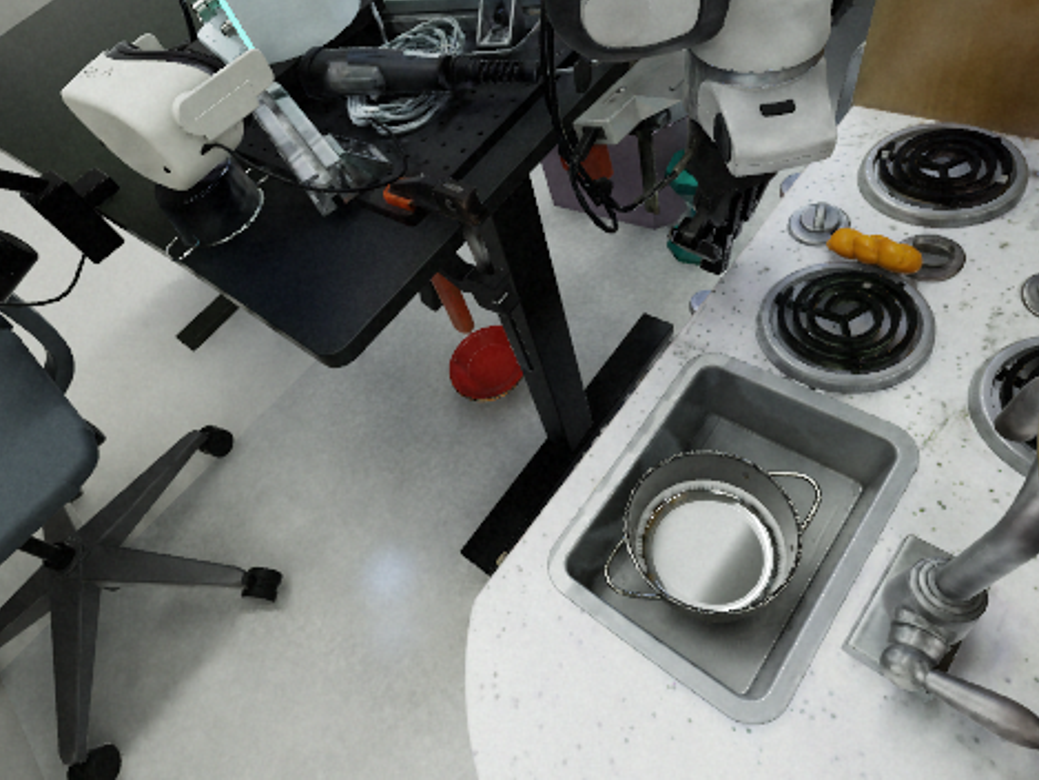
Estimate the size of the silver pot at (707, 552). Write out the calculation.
Real size ≈ 13.3 cm
Edge pixels: (685, 615), (738, 456)
Size in the image = sqrt((738 - 685)^2 + (615 - 456)^2) = 168 px
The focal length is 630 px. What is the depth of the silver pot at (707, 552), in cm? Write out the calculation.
Depth = focal length * real size / size in the image = 630 * 13.3 / 168 = 49.9 cm
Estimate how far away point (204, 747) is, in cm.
106.1
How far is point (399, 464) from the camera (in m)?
1.265
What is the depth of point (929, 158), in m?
0.592
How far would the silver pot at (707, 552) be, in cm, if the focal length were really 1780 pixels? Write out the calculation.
Depth = focal length * real size / size in the image = 1780 * 13.3 / 168 = 140.9 cm
